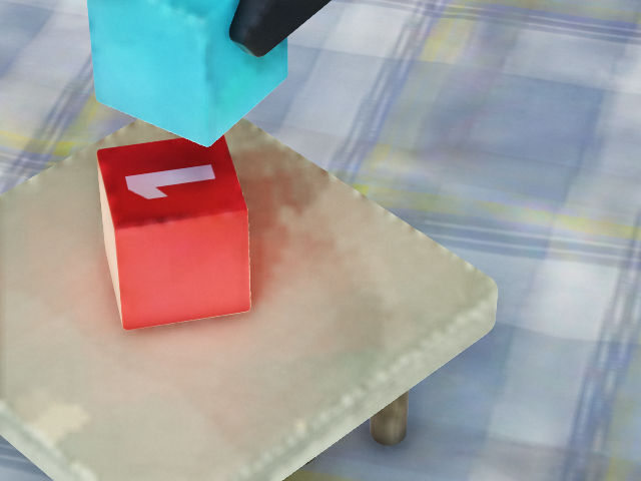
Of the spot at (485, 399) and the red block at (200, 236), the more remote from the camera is the spot at (485, 399).
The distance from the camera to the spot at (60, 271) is forty-five centimetres.
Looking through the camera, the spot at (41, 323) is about forty-three centimetres away.
